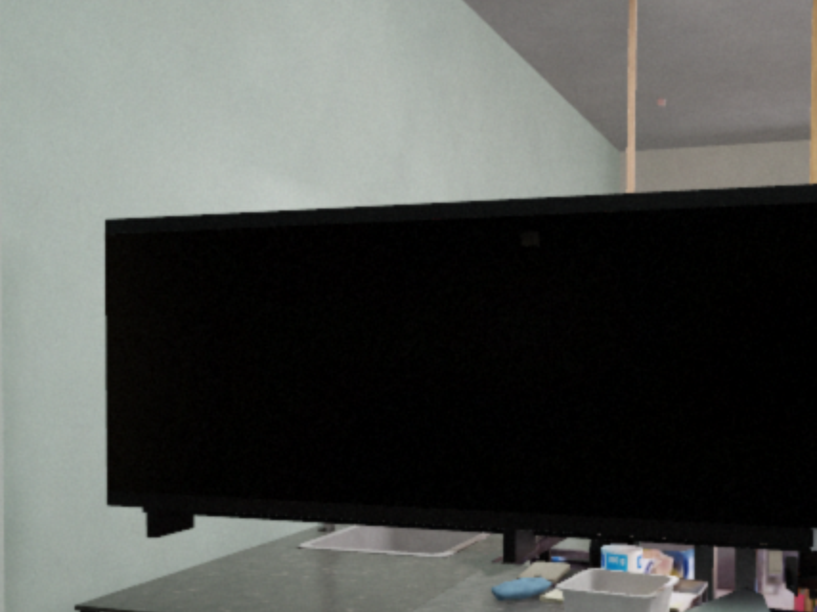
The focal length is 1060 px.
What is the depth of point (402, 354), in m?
1.620
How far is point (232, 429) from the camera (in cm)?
172.3
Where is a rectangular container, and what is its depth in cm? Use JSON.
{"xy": [609, 605], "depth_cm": 162.9}
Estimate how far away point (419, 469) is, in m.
1.615
